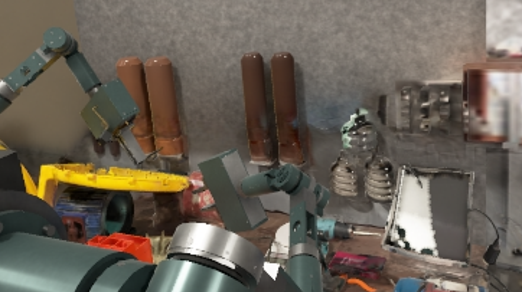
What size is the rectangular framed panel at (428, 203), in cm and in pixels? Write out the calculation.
Physical size: about 22.4 cm
Edge pixels: (425, 261), (431, 168)
Size in pixels = sqrt((431 - 425)^2 + (261 - 168)^2) = 93 px
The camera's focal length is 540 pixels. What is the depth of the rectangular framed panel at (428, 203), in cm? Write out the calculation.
Depth = focal length * physical size / size in pixels = 540 * 22.4 / 93 = 130.1 cm
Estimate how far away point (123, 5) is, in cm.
166.6
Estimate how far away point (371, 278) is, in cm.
128.4
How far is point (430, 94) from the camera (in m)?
1.317
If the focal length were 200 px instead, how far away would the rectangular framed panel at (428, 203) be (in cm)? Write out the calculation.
Depth = focal length * physical size / size in pixels = 200 * 22.4 / 93 = 48.2 cm
